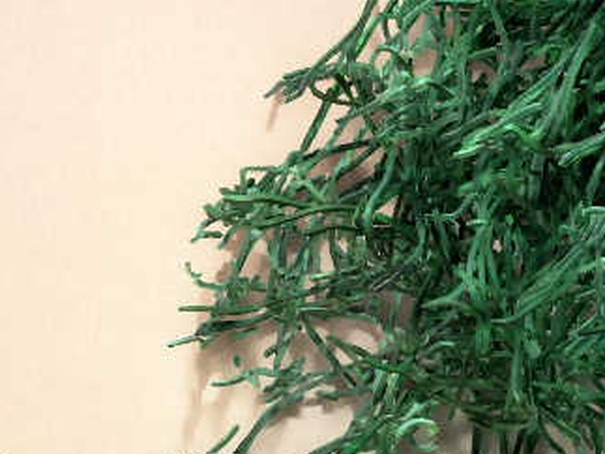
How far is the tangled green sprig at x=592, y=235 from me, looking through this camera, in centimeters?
73.7 centimetres.

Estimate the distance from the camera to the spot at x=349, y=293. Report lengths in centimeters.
84.2 centimetres.

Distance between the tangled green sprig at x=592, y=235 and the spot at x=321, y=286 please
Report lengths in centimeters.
11.6 centimetres.

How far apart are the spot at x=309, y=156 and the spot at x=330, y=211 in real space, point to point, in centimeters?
4.3 centimetres.

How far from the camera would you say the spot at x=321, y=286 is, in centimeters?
83.3 centimetres.

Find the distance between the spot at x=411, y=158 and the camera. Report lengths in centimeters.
80.4 centimetres.

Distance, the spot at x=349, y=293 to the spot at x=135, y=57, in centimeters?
9.8 centimetres.

